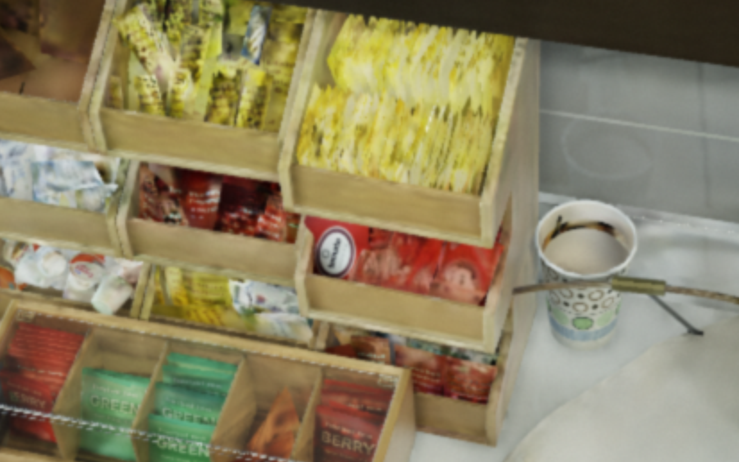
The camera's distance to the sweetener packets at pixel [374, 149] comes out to 138 cm.
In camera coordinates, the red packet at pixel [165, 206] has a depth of 154 cm.
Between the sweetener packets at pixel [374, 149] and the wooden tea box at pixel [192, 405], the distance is 29 cm.
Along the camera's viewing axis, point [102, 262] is 168 cm out.
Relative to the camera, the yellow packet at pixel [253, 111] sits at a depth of 145 cm.
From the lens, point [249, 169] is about 145 cm away.
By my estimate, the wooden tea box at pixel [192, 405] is 151 cm from the camera.
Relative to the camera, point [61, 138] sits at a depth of 148 cm.
